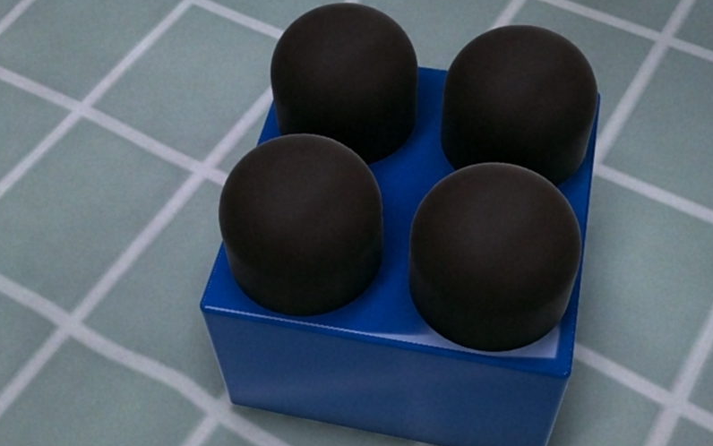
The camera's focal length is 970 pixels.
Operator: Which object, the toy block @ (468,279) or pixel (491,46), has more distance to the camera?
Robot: Pixel (491,46).
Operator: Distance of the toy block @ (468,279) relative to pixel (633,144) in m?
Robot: 0.101 metres.
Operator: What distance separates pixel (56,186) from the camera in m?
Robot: 0.224 metres.
